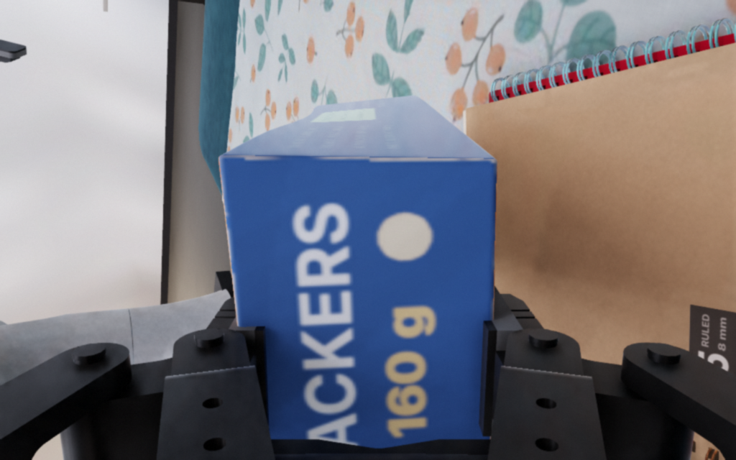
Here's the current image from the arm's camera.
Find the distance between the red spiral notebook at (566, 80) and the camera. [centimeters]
27.8
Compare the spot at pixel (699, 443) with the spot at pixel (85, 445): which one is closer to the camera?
spot at pixel (85, 445)
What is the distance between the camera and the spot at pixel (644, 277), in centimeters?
23.3
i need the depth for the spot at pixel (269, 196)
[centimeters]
10.7
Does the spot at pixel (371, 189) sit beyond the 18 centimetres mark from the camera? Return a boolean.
False
